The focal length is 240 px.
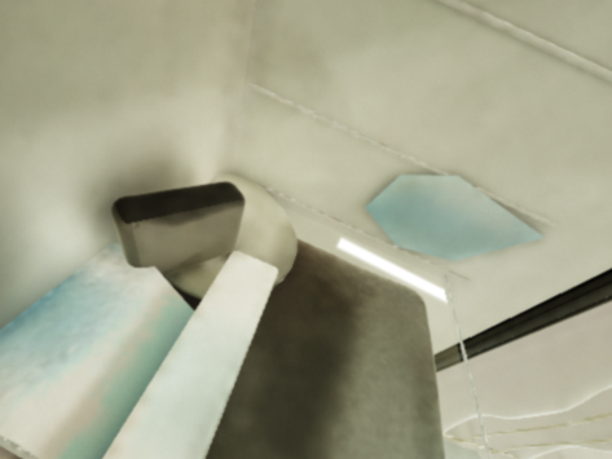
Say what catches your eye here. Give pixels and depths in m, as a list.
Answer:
- rounded block (139, 223): 0.110 m
- pale slab (153, 409): 0.080 m

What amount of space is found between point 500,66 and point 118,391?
26.3 cm

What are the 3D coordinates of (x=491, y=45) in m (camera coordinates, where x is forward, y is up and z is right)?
(0.146, 0.109, 0.109)

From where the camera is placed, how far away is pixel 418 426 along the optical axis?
0.143m

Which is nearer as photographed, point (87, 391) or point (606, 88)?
point (87, 391)

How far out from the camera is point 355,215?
0.789 feet

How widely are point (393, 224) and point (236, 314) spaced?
0.557 feet

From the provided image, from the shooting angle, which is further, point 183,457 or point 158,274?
point 158,274

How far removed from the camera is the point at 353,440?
0.126 meters

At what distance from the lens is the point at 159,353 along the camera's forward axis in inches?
4.38

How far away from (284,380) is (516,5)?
0.244 metres

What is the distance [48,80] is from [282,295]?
0.155 metres

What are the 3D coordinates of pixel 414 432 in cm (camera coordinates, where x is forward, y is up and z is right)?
(14.0, -12.0, 6.4)

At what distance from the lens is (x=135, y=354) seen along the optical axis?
10.6 cm

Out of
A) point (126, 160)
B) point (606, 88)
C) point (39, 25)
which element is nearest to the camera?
point (39, 25)

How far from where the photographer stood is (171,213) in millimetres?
119

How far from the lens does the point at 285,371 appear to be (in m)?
0.138

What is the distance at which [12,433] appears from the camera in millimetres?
77
